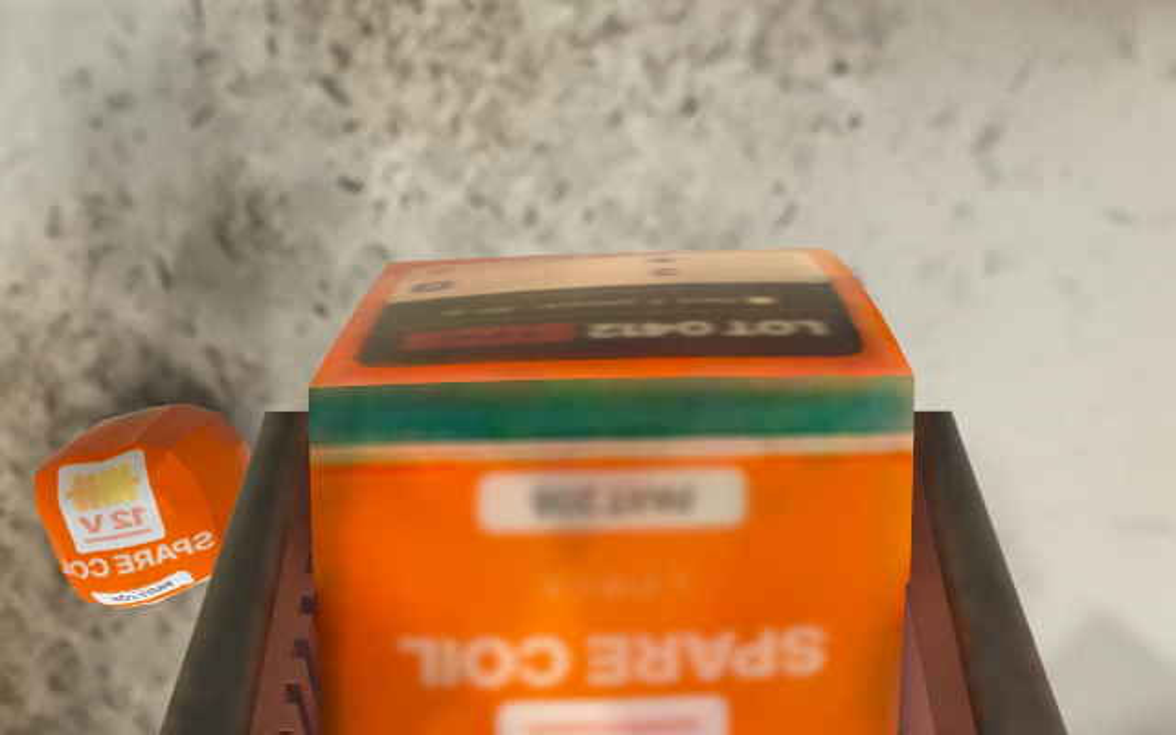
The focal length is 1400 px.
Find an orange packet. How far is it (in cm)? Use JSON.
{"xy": [107, 519], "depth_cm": 23.4}
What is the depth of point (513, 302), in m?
0.128
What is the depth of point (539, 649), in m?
0.113
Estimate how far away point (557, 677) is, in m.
0.114
